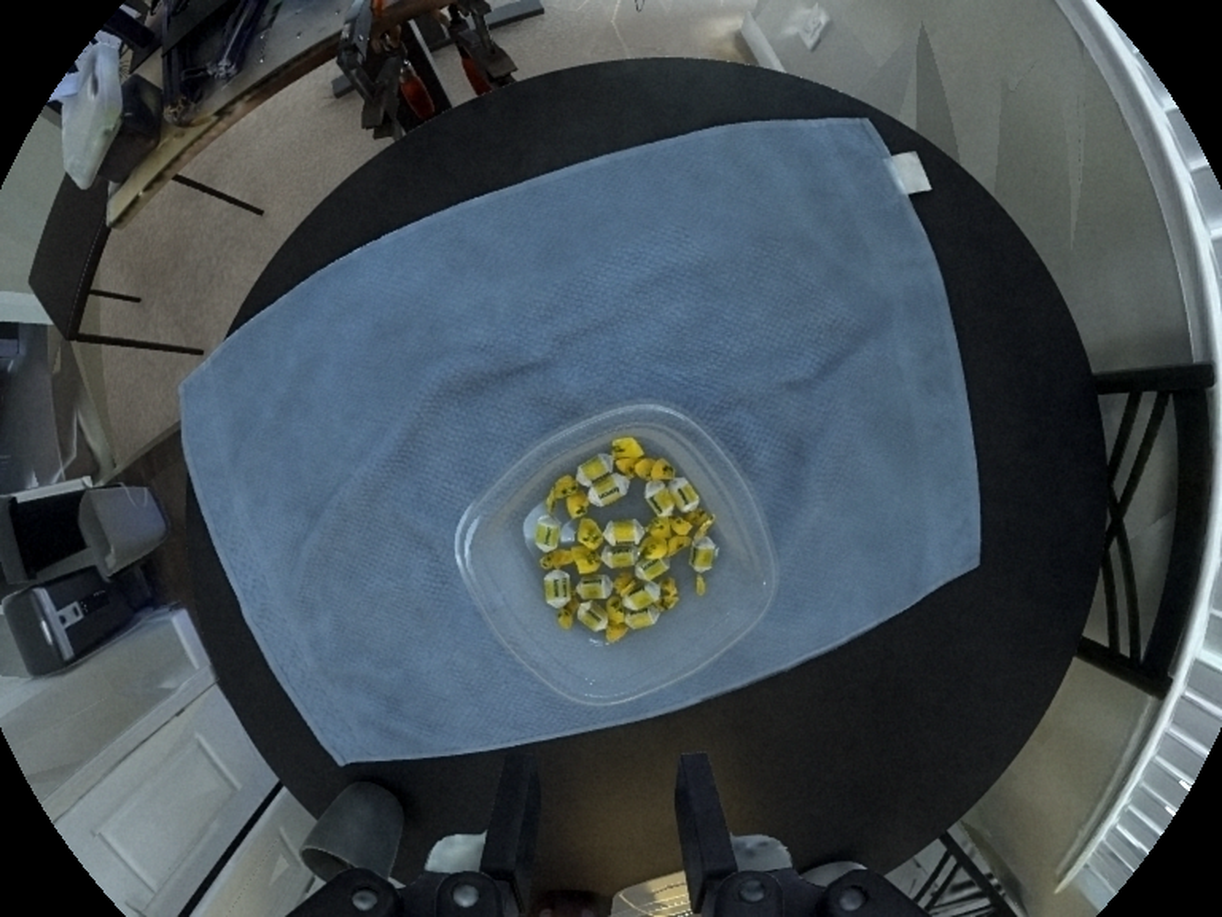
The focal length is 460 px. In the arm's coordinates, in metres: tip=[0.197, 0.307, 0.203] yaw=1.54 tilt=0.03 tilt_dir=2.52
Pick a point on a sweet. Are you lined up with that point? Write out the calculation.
Sweet: pixel (653, 548)
Spot straight below the gripper: (605, 538)
Error right in the image ≈ 0.031 m
Error up in the image ≈ -0.004 m
Image right, in the arm's axes = (cos(yaw), sin(yaw)) = (cos(1.54), sin(1.54)) = (0.031, 1.000)
Image up, in the arm's axes = (-sin(yaw), cos(yaw)) = (-1.000, 0.031)
Move = error right × image right + error up × image up = 0.031 × (0.031, 1.000) + (-0.004) × (-1.000, 0.031) = (0.005, 0.031) m
Target = tip + move = (0.197, 0.307) + (0.005, 0.031) = (0.202, 0.338) m
Length of the move = √(0.005² + 0.031²) = 0.031 m
Lined up (within 0.02 m)? 0.031 ≥ 0.02, so no
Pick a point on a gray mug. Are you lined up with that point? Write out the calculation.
Gray mug: pixel (355, 842)
Spot straight below the gripper: (605, 538)
Error right in the image ≈ -0.225 m
Error up in the image ≈ -0.281 m
Image right, in the arm's axes = (cos(yaw), sin(yaw)) = (cos(1.54), sin(1.54)) = (0.031, 1.000)
Image up, in the arm's axes = (-sin(yaw), cos(yaw)) = (-1.000, 0.031)
Move = error right × image right + error up × image up = -0.225 × (0.031, 1.000) + (-0.281) × (-1.000, 0.031) = (0.274, -0.234) m
Target = tip + move = (0.197, 0.307) + (0.274, -0.234) = (0.471, 0.073) m
Length of the move = √(0.274² + (-0.234)²) = 0.360 m
Lined up (within 0.02 m)? 0.360 ≥ 0.02, so no
